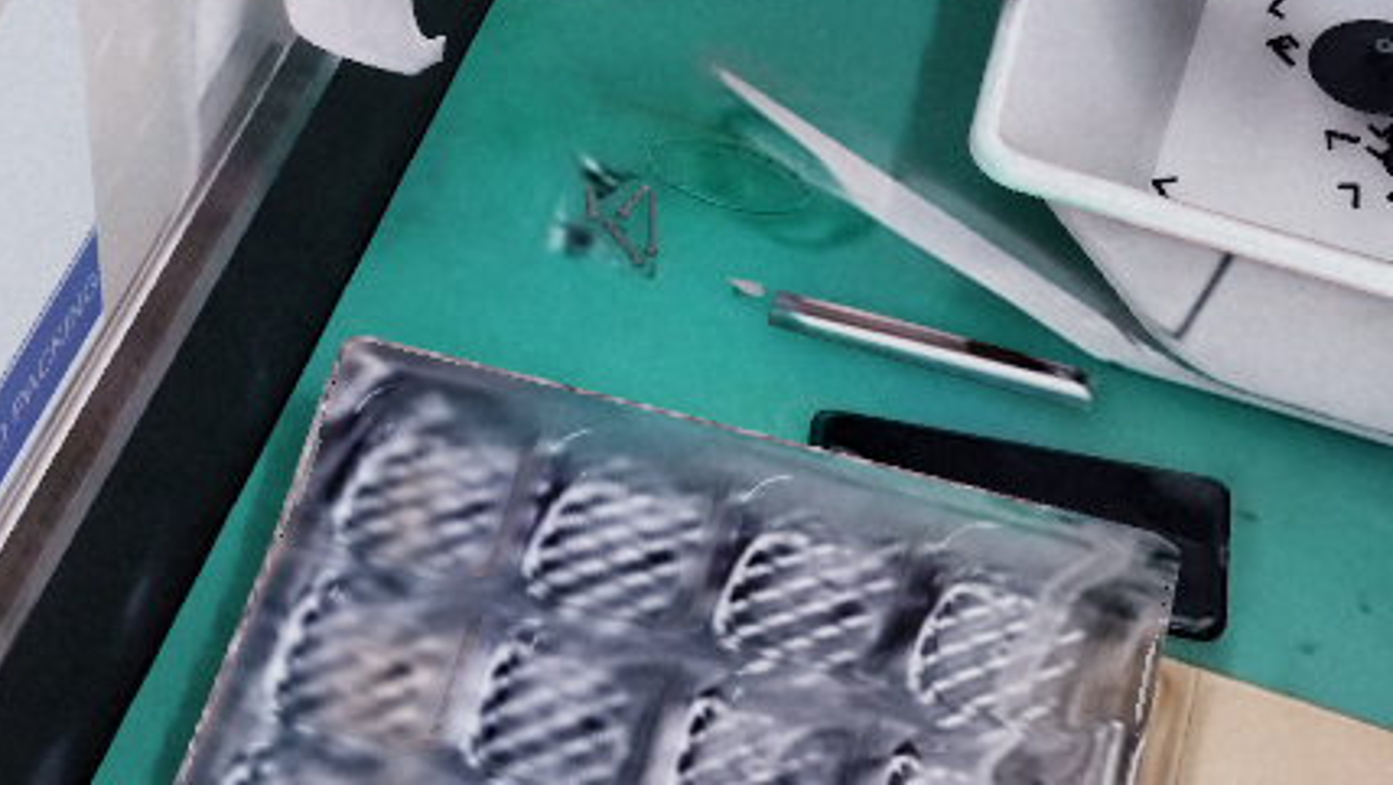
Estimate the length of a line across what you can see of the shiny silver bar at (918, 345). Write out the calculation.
Real size: about 13.6 cm
Edges: (771, 306), (1093, 393)
Size in the image = sqrt((1093 - 771)^2 + (393 - 306)^2) = 334 px
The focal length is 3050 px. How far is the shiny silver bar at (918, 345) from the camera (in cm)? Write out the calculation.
Depth = focal length * real size / size in the image = 3050 * 13.6 / 334 = 124.2 cm
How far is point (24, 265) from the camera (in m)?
0.879
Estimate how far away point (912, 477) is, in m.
1.123
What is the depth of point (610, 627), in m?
1.094
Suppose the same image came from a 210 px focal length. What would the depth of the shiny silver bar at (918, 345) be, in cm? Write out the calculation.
Depth = focal length * real size / size in the image = 210 * 13.6 / 334 = 8.6 cm
